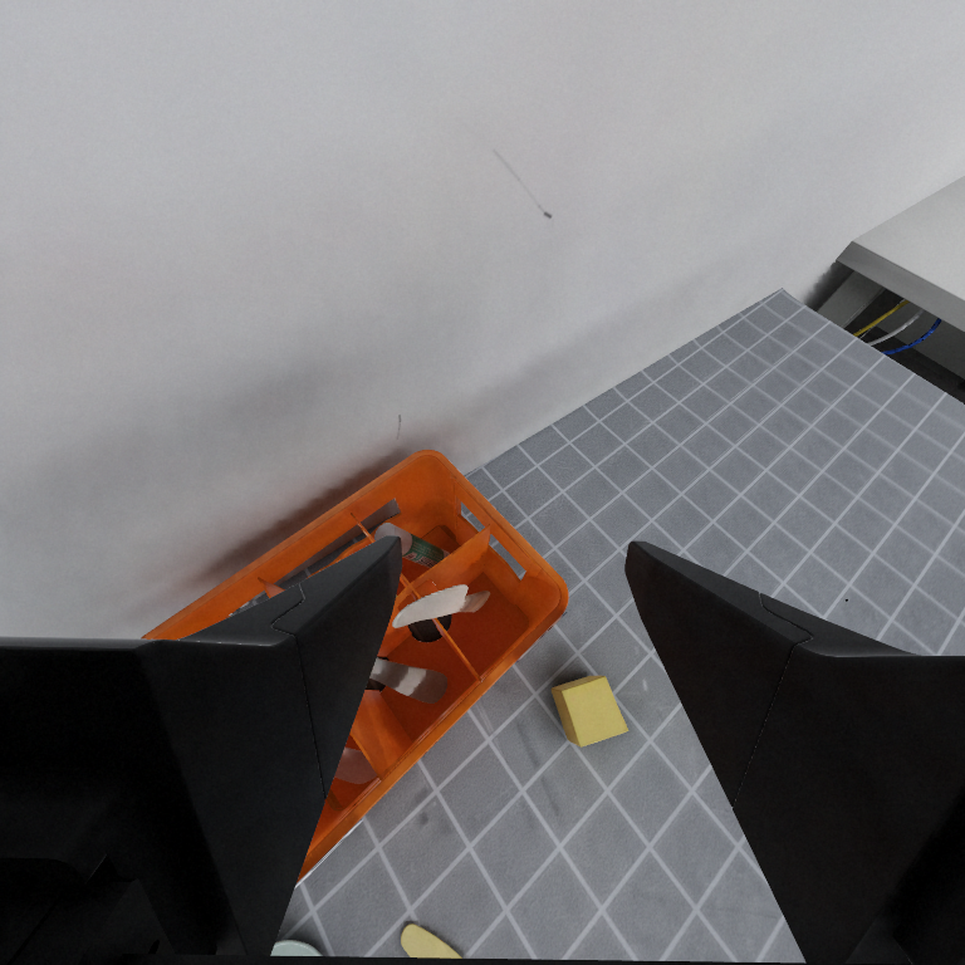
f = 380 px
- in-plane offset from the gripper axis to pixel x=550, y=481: Right by 6 cm, then down by 7 cm.
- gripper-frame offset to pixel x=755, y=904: Right by 17 cm, then down by 28 cm, then forward by 4 cm.
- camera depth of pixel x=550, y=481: 39 cm.
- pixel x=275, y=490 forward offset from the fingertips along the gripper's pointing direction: 13 cm.
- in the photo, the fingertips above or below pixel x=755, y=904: Above.
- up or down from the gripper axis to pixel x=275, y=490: Down.
